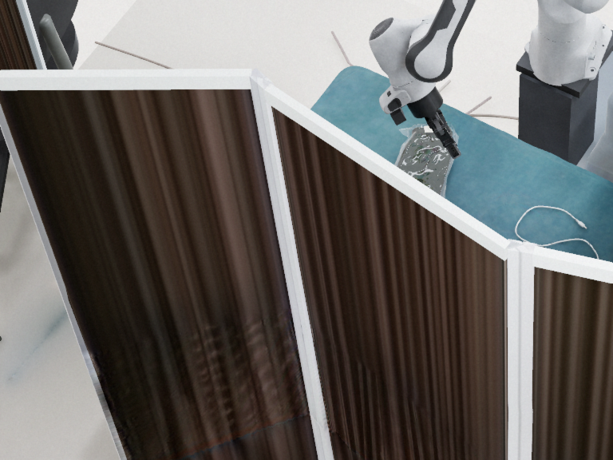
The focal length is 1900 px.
Between the point at 480,114 and the point at 503,172, the one that lies farther from the camera is the point at 480,114.
The distance between the lens and the point at 537,212 is 4.3 meters.
The segment joining the point at 480,114 and the point at 383,26 has a length of 1.2 meters.
The point at 383,26 has a depth from the camera of 4.1 meters.
The point at 504,160 appears at a camera distance of 4.4 meters.
The distance from the camera to the point at 563,217 is 4.3 meters.
Seen from the camera, the point at 537,77 lies at a depth of 4.5 meters.
From the point at 503,172 to the point at 563,217 it is 0.2 meters.
